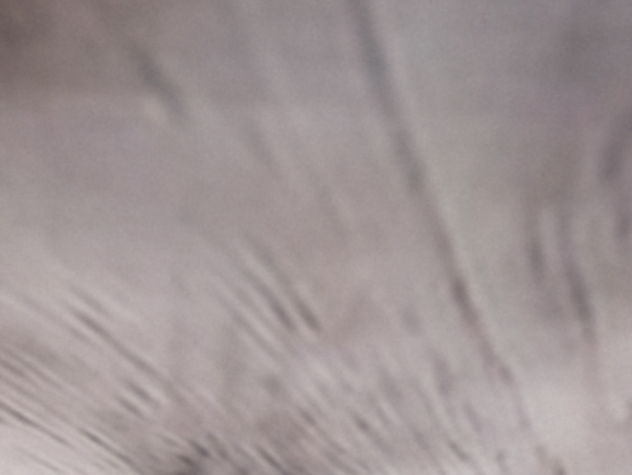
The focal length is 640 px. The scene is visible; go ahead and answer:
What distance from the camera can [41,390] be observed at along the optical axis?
0.077 meters

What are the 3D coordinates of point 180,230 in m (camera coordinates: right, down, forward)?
(-0.012, -0.001, 0.056)

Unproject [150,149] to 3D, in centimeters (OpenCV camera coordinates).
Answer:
(-1.3, -0.7, 4.9)

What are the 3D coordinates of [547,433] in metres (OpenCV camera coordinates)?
(0.030, 0.025, 0.084)

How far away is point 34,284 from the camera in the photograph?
0.201 ft

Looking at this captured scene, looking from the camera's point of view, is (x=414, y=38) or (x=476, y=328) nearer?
(x=414, y=38)

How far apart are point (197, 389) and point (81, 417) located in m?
0.018

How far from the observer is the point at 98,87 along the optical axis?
45mm

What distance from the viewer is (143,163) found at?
5.0 centimetres

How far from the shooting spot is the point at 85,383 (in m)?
0.075

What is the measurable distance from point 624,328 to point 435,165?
3.1cm

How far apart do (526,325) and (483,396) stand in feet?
0.048

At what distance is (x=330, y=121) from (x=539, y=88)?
0.049ft

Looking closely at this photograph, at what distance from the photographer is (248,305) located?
0.064m

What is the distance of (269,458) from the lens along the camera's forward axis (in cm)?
9.0

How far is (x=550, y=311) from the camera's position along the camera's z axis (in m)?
0.065

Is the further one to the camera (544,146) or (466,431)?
(466,431)

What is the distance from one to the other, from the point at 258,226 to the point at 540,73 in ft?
0.084

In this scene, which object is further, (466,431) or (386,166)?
(466,431)

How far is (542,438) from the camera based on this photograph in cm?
8.5

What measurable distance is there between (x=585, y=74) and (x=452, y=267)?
0.071ft
